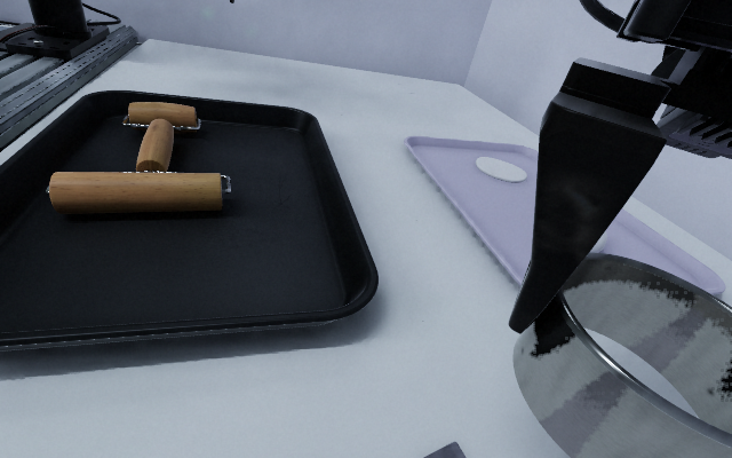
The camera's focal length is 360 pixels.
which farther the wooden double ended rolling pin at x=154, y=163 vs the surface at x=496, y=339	The wooden double ended rolling pin at x=154, y=163
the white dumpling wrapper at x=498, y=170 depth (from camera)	46.2 centimetres
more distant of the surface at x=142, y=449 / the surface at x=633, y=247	The surface at x=633, y=247
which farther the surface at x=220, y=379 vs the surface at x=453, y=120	The surface at x=453, y=120
